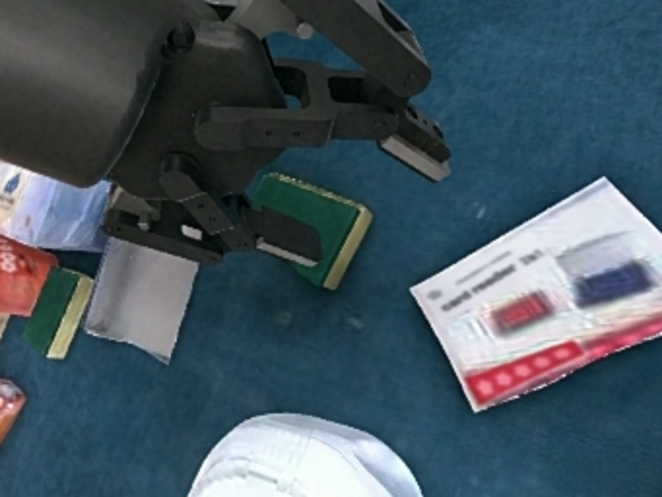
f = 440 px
The 3D distance between the surface at x=373, y=228 and the surface at x=499, y=288 comes to 11.0 cm.
Straight-line distance, the surface at x=245, y=398 to the surface at x=332, y=123: 29.9 cm.
Relative to the surface at x=208, y=259, the surface at x=373, y=228 is further back by 16.5 cm.
